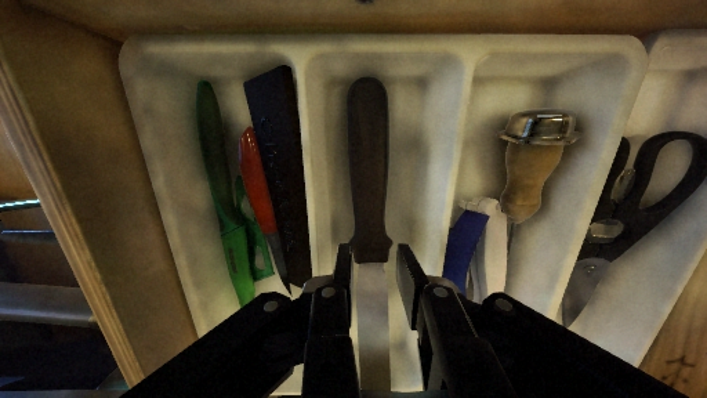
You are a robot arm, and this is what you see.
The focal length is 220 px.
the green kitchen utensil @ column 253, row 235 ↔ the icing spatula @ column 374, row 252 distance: 10.9 cm
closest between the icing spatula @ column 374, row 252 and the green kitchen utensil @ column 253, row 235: the icing spatula
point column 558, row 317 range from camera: 23.3 cm
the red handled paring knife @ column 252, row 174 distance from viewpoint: 17.2 cm
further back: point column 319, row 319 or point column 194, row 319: point column 194, row 319
